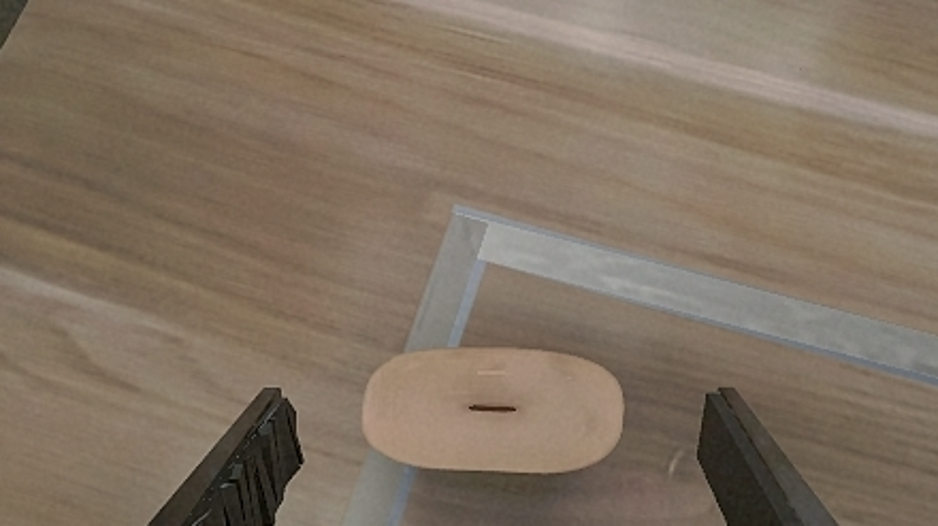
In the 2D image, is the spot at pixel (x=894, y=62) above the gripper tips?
Yes.
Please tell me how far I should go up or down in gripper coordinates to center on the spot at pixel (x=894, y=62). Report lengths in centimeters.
In the gripper's own frame, the vertical correction needed to align with the spot at pixel (x=894, y=62) is 7.8 cm up.
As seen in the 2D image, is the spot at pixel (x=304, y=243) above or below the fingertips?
The spot at pixel (x=304, y=243) appears above the fingertips in the 2D image.
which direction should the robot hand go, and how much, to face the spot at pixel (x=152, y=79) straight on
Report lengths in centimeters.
The move is 15.1 cm to the left and 7.2 cm up.
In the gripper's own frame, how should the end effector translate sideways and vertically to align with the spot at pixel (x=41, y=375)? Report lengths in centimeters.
The in-plane displacement from the gripper axis to the spot at pixel (x=41, y=375) amounts to 17.6 cm to the left and 3.1 cm down.
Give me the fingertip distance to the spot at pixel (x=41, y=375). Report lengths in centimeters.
I estimate 19.3 cm.
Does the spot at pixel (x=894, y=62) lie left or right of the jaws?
Right for the spot at pixel (x=894, y=62).
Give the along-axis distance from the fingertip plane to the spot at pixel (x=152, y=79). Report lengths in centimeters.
The spot at pixel (x=152, y=79) is 14.5 cm ahead.
